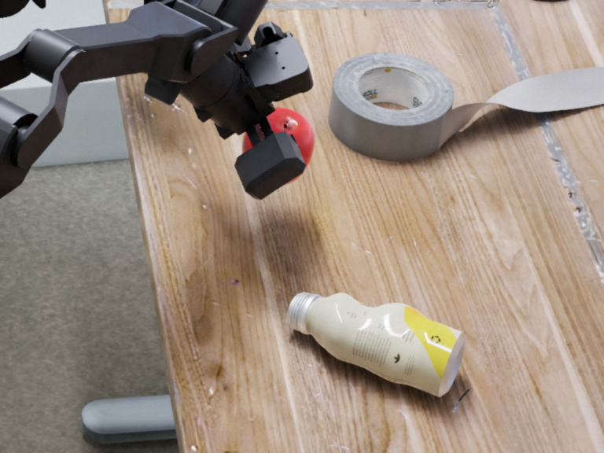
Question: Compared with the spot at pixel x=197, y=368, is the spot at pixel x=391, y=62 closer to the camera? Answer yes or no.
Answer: no

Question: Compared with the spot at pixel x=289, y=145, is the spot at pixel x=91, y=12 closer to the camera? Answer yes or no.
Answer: no

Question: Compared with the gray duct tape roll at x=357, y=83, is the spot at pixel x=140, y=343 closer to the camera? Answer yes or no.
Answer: no

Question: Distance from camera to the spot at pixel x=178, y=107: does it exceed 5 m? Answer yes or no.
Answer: no

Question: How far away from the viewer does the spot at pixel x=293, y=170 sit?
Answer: 2.21 m

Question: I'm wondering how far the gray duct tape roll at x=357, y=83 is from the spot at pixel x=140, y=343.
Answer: 1.09 m

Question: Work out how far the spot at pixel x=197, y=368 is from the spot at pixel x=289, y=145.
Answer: 0.23 m

